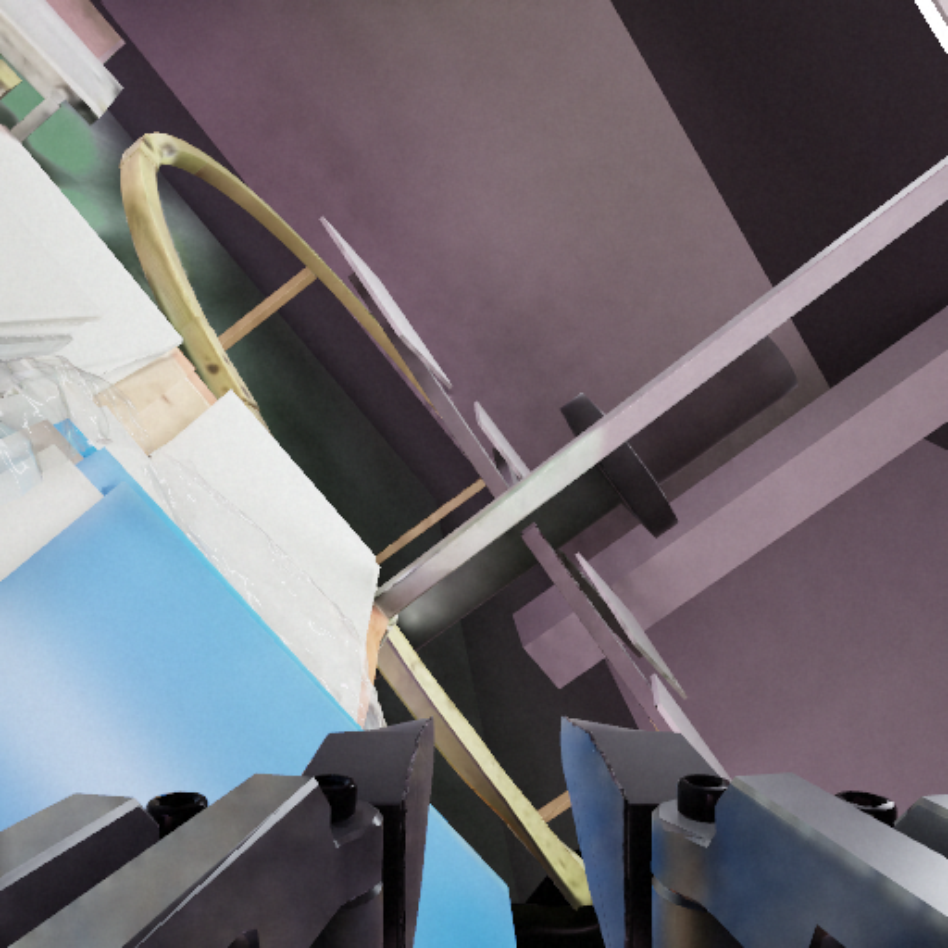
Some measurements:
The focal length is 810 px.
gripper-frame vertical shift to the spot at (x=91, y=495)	1.8 inches up
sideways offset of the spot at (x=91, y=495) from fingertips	7.6 inches left
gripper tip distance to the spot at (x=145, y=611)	11.1 inches
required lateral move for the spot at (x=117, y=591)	Left
